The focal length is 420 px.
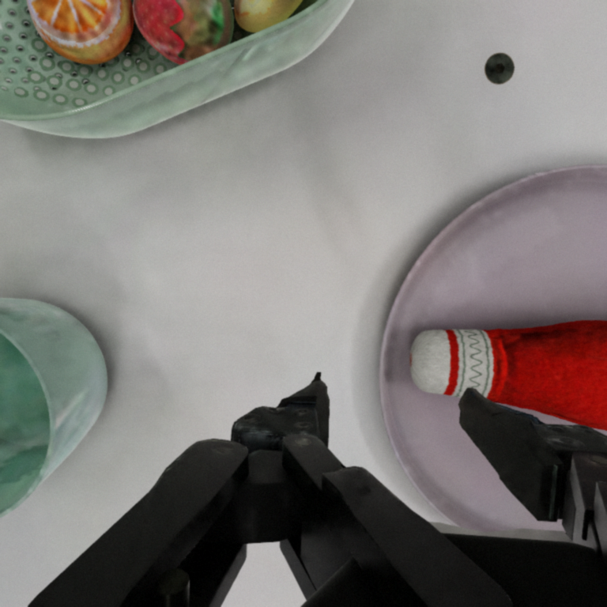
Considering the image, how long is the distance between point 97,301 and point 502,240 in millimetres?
284

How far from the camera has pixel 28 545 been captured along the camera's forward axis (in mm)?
315

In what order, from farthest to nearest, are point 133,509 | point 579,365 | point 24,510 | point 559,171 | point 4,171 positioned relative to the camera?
point 24,510
point 4,171
point 559,171
point 579,365
point 133,509

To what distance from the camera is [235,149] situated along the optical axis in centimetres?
28.0

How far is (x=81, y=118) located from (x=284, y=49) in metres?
0.103

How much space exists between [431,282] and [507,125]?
0.381ft

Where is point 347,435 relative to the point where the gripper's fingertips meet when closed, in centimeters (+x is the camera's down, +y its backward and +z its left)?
(5.6, -11.6, 0.7)

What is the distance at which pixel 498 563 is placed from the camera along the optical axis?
2.69 inches

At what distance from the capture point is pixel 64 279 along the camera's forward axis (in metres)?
0.290

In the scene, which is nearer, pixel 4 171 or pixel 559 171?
pixel 559 171

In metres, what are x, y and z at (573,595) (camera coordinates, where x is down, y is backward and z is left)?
(0.044, -0.062, -0.040)

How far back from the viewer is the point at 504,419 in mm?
145

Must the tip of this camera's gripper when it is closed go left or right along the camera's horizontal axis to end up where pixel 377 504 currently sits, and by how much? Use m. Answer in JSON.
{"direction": "left", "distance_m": 0.027}

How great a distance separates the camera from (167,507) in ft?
0.245

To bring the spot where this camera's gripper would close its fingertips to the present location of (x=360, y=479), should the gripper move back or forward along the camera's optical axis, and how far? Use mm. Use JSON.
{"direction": "back", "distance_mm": 111}

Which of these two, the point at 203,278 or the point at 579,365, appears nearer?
the point at 579,365

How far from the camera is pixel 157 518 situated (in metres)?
0.072

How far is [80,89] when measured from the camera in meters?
0.266

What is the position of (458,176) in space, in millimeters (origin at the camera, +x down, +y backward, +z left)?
(-86, -283, -106)

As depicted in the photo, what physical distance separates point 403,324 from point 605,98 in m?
0.201

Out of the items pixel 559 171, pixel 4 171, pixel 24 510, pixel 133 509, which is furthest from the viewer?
pixel 24 510

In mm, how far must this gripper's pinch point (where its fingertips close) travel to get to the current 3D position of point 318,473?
106

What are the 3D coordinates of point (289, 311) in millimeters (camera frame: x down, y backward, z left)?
(6, -294, 10)

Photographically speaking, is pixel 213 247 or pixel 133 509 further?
pixel 213 247

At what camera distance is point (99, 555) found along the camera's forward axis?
63mm

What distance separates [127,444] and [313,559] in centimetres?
25.9

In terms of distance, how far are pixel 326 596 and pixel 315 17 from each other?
216 millimetres
